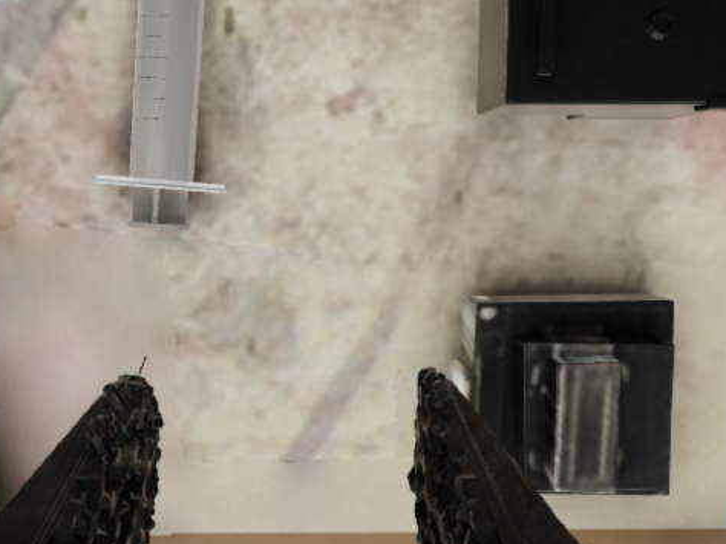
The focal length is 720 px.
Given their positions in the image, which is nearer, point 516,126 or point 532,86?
point 532,86

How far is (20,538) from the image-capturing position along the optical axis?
6.5 centimetres

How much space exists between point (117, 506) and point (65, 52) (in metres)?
0.124

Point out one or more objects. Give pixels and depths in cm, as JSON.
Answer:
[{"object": "clear syringe", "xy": [163, 26], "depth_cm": 15.7}, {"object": "black ink cartridge", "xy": [578, 29], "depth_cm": 14.2}]

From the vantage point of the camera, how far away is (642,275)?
19.1cm

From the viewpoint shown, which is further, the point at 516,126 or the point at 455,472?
the point at 516,126

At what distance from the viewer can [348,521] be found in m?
0.190

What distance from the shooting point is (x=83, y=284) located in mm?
175

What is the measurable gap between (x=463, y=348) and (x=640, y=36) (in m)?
0.082

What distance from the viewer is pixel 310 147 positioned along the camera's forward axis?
0.178m

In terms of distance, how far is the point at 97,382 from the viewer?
0.178m

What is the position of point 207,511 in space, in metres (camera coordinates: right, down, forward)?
(-0.041, 0.063, 0.185)

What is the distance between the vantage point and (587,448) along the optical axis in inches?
6.57

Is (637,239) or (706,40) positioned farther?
(637,239)

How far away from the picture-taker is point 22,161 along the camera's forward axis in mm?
170

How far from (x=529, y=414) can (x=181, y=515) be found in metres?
0.092

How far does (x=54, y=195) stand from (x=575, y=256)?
0.433ft

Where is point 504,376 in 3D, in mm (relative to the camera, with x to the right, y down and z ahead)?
(34, 25, 178)
